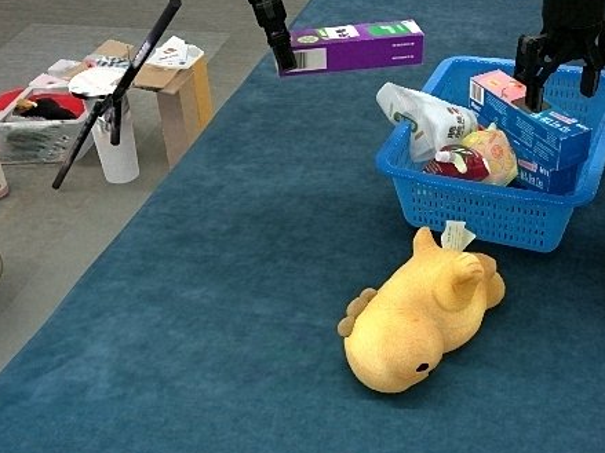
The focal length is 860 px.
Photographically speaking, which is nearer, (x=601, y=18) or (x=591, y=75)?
(x=601, y=18)

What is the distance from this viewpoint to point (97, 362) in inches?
38.72

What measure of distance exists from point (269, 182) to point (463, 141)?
0.286 meters

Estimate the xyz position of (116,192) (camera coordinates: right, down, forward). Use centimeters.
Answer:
(-57.5, -10.6, 264.6)

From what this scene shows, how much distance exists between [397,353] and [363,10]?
1.053 m

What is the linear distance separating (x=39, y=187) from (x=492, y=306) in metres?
1.998

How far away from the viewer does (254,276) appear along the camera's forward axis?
109.3 cm

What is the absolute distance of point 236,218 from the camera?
3.934ft

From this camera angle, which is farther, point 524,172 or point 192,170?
point 192,170

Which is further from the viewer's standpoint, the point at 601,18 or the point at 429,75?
the point at 429,75

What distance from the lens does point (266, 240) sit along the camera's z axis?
1.153 m

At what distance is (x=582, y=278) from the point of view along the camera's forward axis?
1049 mm

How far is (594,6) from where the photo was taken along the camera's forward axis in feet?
3.368

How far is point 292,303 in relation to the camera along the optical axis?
3.430 ft

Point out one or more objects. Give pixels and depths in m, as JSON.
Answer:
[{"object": "white snack bag", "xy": [411, 106], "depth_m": 1.163}, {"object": "purple toothpaste box", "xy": [357, 46], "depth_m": 1.027}, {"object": "biscuit box", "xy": [502, 92], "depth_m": 1.226}, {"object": "plush dinosaur", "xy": [407, 317], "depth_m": 0.896}]

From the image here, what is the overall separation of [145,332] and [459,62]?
0.636 metres

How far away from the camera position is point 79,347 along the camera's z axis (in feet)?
3.300

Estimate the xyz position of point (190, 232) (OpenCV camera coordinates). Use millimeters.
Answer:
(-153, 8, 1180)
